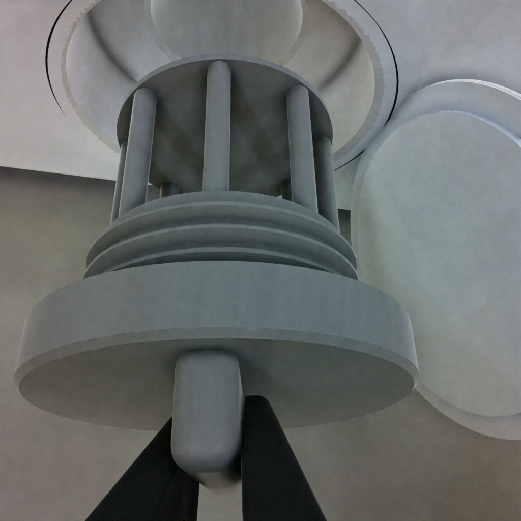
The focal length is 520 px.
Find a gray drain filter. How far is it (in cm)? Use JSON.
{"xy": [237, 284], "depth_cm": 6.2}
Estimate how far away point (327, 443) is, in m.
0.216
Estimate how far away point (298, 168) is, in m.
0.091
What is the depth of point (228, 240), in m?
0.076
